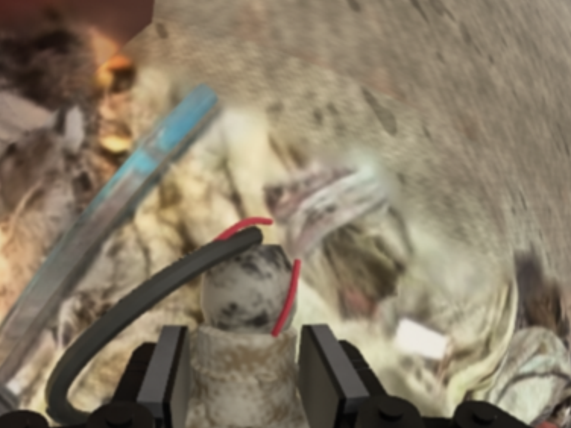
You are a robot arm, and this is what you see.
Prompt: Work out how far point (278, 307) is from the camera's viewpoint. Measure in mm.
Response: Point (278, 307) sits about 92 mm away.

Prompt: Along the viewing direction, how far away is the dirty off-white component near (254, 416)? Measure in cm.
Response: 8.6 cm or so.

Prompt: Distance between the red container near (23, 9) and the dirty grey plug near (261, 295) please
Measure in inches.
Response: Close to 5.3 in.

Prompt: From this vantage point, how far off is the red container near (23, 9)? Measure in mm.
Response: 100 mm from the camera.

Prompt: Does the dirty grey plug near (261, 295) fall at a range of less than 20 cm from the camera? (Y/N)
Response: Y

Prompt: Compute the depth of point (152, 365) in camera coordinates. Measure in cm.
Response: Point (152, 365) sits about 7.2 cm away.

